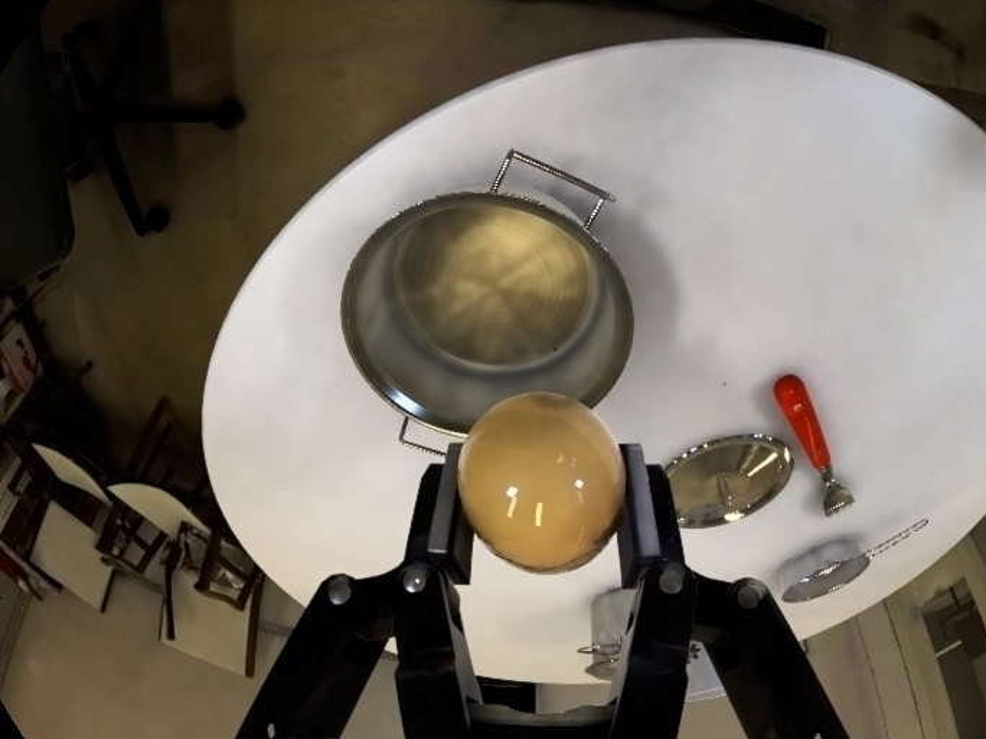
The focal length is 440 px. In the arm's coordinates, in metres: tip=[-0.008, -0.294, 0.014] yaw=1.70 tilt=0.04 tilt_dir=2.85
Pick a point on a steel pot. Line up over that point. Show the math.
Steel pot: at (417, 287)
Spot straight below the gripper: (544, 437)
Offset right in the picture ≈ -0.052 m
Offset up in the picture ≈ 0.021 m
Picture right, in the arm's axes = (cos(yaw), sin(yaw)) = (cos(1.70), sin(1.70)) = (-0.129, 0.992)
Picture up, in the arm's axes = (-sin(yaw), cos(yaw)) = (-0.992, -0.129)
Move = offset right × picture right + offset up × picture up = -0.052 × (-0.129, 0.992) + 0.021 × (-0.992, -0.129) = (-0.014, -0.054) m
Target = tip + move = (-0.008, -0.294) + (-0.014, -0.054) = (-0.022, -0.348) m
Distance to move = √((-0.014)² + (-0.054)²) = 0.056 m
Lined up to begin with (within 0.02 m)? 0.056 ≥ 0.02, so no
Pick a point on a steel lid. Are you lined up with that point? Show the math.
Steel lid: at (756, 466)
Spot straight below the gripper: (544, 437)
Offset right in the picture ≈ 0.131 m
Offset up in the picture ≈ -0.100 m
Picture right, in the arm's axes = (cos(yaw), sin(yaw)) = (cos(1.70), sin(1.70)) = (-0.129, 0.992)
Picture up, in the arm's axes = (-sin(yaw), cos(yaw)) = (-0.992, -0.129)
Move = offset right × picture right + offset up × picture up = 0.131 × (-0.129, 0.992) + (-0.100) × (-0.992, -0.129) = (0.082, 0.143) m
Target = tip + move = (-0.008, -0.294) + (0.082, 0.143) = (0.074, -0.151) m
Distance to move = √(0.082² + 0.143²) = 0.165 m
Lined up (within 0.02 m)? 0.165 ≥ 0.02, so no
